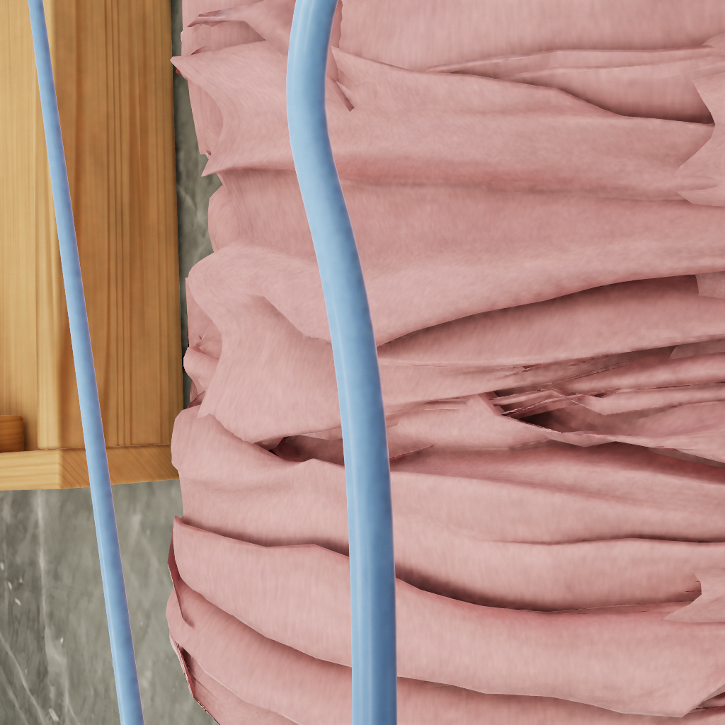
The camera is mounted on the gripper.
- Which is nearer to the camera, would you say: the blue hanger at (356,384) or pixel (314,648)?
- The blue hanger at (356,384).
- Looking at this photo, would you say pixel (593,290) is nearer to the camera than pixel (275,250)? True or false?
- True.
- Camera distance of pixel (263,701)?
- 9.4 in.
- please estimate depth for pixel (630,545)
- 7.2 in.
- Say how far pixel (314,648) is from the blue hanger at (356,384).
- 7.2 in.
